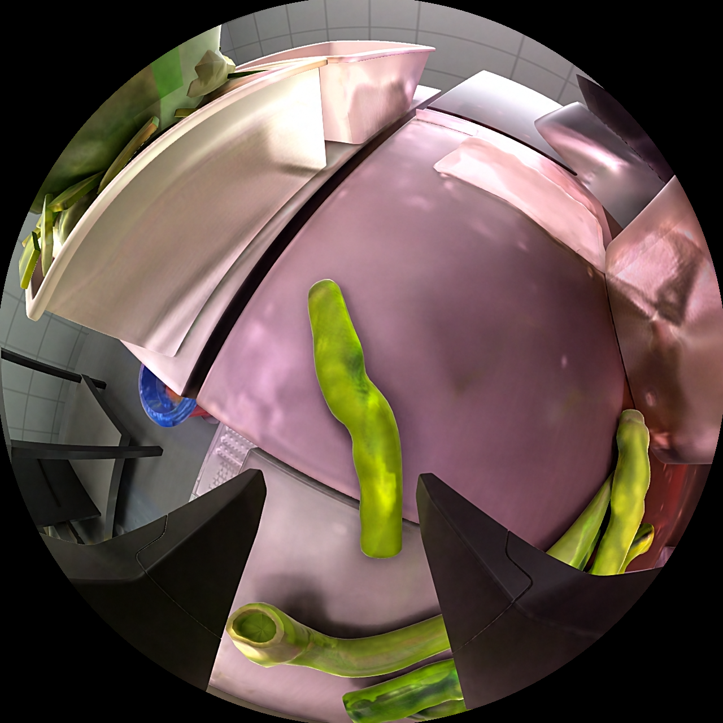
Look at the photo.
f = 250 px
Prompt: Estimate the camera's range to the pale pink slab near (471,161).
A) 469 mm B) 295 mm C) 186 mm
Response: C)

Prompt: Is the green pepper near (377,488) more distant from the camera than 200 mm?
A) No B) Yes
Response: A)

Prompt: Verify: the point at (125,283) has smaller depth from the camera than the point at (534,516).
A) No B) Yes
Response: B)

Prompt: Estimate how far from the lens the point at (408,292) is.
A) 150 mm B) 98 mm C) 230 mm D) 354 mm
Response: A)

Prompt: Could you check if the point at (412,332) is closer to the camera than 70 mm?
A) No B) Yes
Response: A)

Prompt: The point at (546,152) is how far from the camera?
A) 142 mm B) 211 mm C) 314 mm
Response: B)

